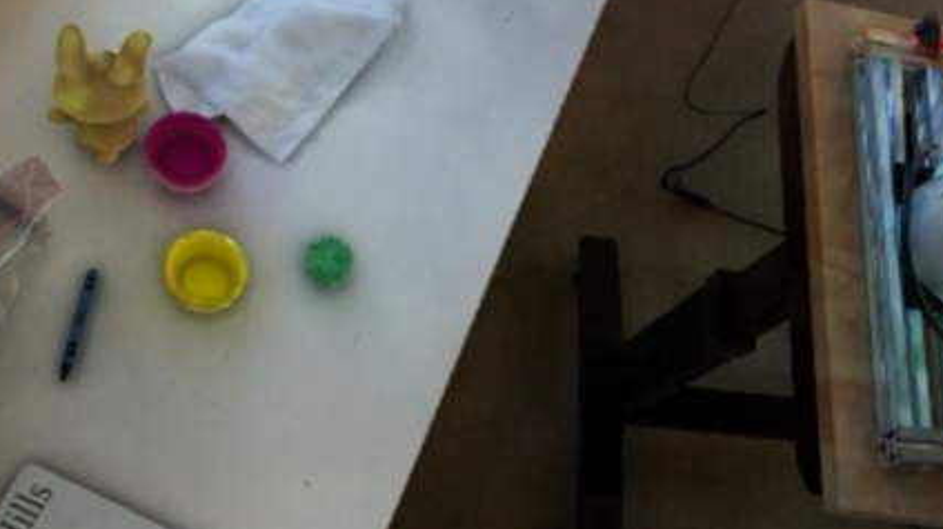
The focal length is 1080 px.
- How much distance separates the camera from the yellow bunny toy at (107, 85) in cm? Answer in JSON.
- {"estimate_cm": 74}
- For a 3 cm opening, is the yellow bowl at (199, 287) narrow enough? Answer in JSON.
- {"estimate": false}
- Measure the width of the pink bowl at (176, 141) from the image. Measure in cm. Answer in JSON.
- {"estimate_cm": 6}
